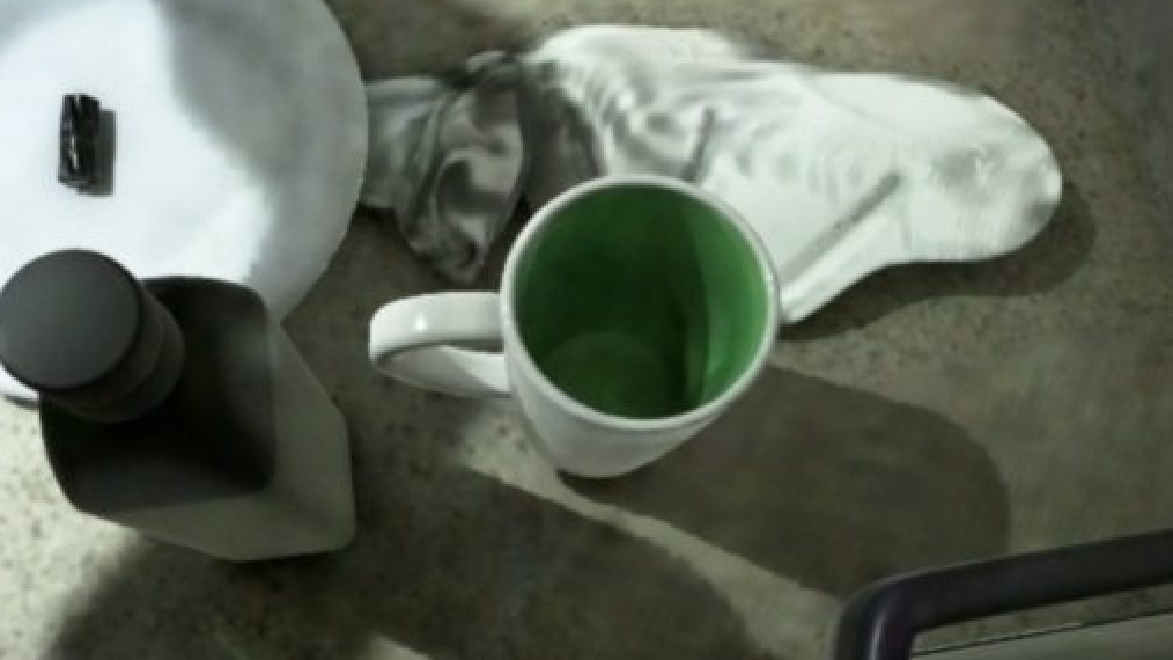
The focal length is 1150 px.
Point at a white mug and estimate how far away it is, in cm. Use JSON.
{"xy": [653, 336], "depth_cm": 47.1}
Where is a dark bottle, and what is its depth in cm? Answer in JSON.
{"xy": [257, 496], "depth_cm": 30.3}
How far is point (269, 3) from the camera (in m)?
0.504
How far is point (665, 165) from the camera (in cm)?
48.1
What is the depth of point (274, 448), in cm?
29.9
